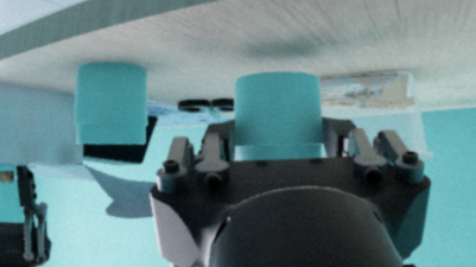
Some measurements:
| jaw tips to the open cardboard box at column 35, row 138 forward along the gripper's pointing direction (cm) | 6 |
| TCP centering move for the open cardboard box at column 35, row 138 (cm) | left 21 and down 4 |
